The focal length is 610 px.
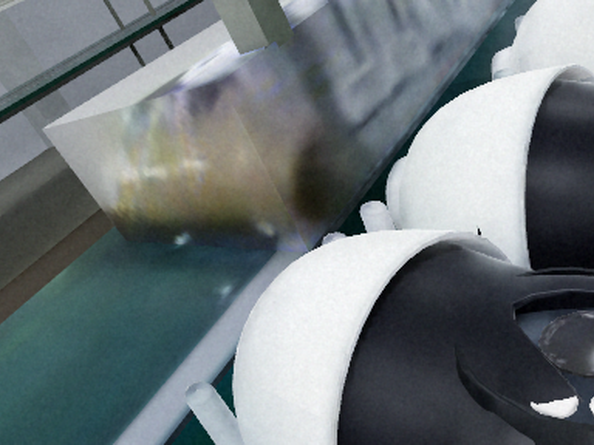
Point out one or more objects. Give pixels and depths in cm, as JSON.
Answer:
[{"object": "box", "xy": [220, 170], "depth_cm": 53.7}]

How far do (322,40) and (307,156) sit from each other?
0.12 meters

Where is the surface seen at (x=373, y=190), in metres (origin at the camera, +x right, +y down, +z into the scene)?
(0.074, -0.031, 0.588)

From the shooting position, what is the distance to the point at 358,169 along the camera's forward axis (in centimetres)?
59.4

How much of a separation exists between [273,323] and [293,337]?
0.01 metres

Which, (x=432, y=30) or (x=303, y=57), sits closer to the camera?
(x=303, y=57)

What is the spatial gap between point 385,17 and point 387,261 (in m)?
0.55

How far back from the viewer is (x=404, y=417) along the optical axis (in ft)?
0.46

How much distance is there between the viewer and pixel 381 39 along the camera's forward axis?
0.64m

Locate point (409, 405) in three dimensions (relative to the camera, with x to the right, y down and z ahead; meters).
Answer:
(0.026, 0.042, 0.139)

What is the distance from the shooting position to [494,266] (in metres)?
0.17

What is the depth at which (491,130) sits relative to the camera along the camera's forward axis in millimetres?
207

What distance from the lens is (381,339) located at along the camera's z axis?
15.1cm

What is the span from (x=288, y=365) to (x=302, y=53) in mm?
425

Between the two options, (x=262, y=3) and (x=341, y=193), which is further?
(x=341, y=193)

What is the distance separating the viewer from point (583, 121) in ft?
0.65

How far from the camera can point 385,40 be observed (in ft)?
2.13

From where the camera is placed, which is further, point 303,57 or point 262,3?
point 303,57
